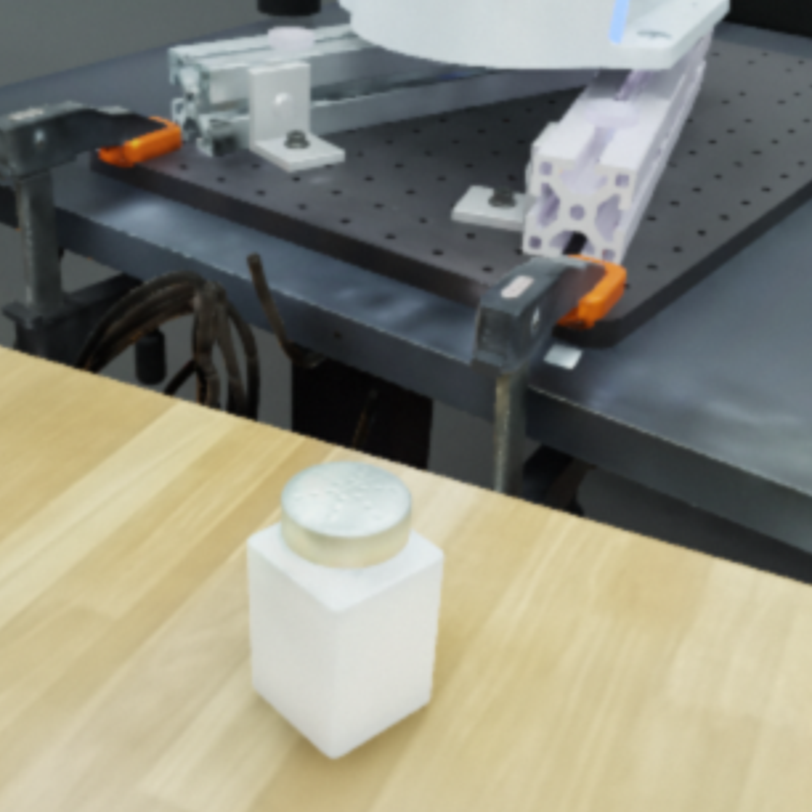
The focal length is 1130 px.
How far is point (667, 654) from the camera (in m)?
0.32
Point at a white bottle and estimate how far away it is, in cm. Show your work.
Location: (314, 630)
Endpoints: (344, 461), (344, 752)
Span in pixels = 752 - 461 = 291 px
Real span: about 7.3 cm
Depth = focal length * real span / span in pixels = 1130 * 7.3 / 291 = 28.3 cm
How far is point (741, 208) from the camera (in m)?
0.54
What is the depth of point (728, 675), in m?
0.31
